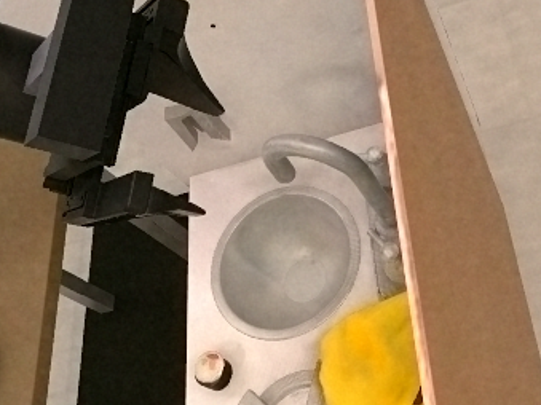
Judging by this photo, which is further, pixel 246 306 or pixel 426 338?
pixel 246 306

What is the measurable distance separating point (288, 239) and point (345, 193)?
9.6cm

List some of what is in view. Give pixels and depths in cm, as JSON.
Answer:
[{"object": "spout", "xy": [361, 177], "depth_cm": 58.2}, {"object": "sink bowl", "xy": [316, 236], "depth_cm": 77.4}]

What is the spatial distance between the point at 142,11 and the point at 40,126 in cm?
13.4

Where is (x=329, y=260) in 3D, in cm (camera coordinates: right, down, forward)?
(6.3, 6.1, 76.4)

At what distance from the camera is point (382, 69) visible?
1.267ft

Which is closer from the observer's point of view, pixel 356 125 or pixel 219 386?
pixel 219 386

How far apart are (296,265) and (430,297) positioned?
0.443 meters

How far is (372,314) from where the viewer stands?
2.061ft

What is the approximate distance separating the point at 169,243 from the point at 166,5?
32.77 inches

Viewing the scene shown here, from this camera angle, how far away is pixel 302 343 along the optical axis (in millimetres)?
678

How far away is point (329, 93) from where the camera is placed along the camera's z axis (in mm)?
696

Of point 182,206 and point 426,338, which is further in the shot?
point 182,206

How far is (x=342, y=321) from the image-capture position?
25.25 inches

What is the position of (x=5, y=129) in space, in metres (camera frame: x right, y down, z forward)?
(-0.131, -0.036, 0.370)

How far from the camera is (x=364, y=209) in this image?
70.9 centimetres

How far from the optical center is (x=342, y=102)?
71.0cm

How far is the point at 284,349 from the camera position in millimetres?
684
